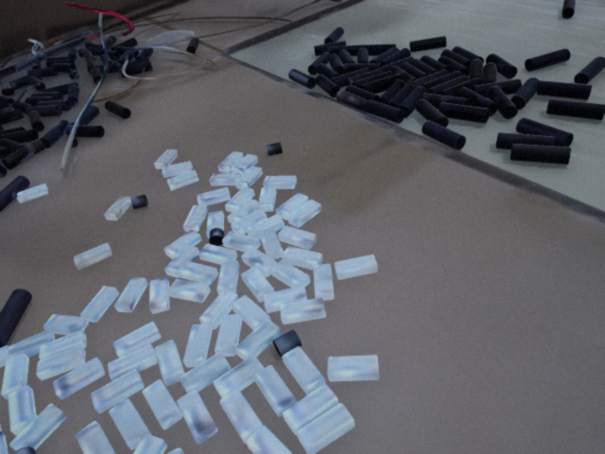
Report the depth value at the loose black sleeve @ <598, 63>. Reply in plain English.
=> Around 22.1 centimetres.
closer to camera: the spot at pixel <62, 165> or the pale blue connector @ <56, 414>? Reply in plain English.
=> Pretty sure it's the pale blue connector @ <56, 414>.
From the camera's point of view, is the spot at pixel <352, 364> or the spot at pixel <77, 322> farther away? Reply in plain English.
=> That's the spot at pixel <77, 322>.
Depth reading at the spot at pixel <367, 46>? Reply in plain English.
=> Somewhere near 28.4 centimetres.
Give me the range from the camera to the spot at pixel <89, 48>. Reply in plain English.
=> About 37.2 centimetres from the camera.
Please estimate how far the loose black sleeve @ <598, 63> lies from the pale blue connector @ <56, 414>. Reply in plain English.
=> I'd say 25.3 centimetres.
